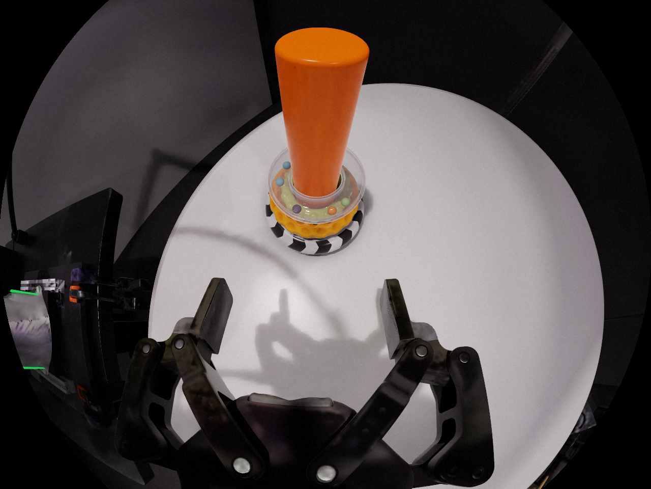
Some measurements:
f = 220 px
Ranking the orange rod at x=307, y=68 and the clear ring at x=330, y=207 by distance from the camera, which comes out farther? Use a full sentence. Of the orange rod at x=307, y=68 and the clear ring at x=330, y=207, the more remote from the camera is the clear ring.
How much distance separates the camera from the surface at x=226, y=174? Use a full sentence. The distance between the lens and the surface at x=226, y=174 is 0.26m.
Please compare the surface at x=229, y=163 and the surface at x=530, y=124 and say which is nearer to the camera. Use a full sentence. Of the surface at x=229, y=163 and the surface at x=530, y=124, the one in front from the camera's view is the surface at x=229, y=163.
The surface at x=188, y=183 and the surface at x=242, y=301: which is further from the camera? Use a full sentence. Comparing how far the surface at x=188, y=183 and the surface at x=242, y=301 are from the camera, the farther is the surface at x=188, y=183.
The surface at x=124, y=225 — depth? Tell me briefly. The surface at x=124, y=225 is at a depth of 1.20m.
